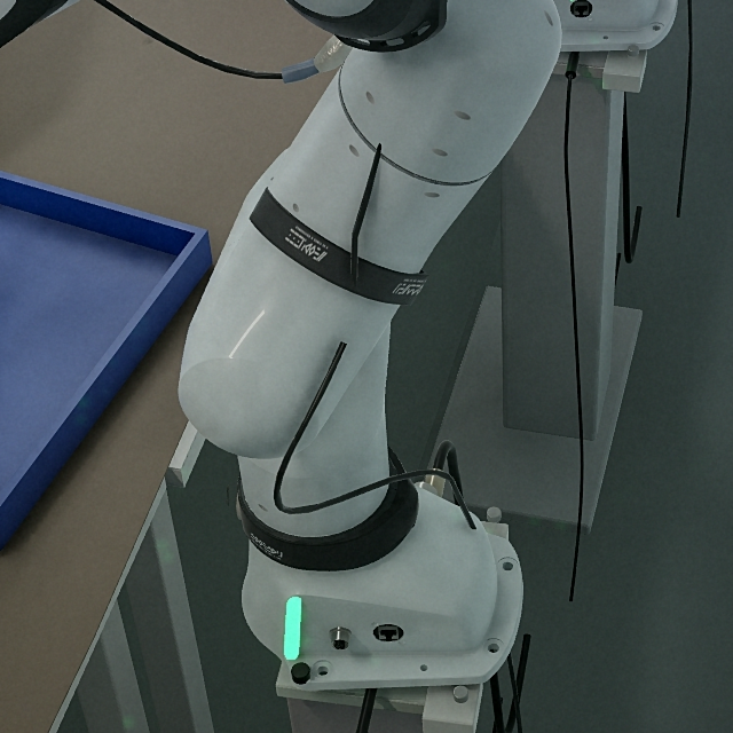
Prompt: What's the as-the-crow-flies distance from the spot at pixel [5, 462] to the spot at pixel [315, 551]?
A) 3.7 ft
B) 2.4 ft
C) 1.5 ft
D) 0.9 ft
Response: D)

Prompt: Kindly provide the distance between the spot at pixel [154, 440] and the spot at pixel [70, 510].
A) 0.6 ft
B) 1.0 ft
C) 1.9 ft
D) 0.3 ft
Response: D)

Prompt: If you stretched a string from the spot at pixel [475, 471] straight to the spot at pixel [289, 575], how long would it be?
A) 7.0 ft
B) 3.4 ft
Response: B)

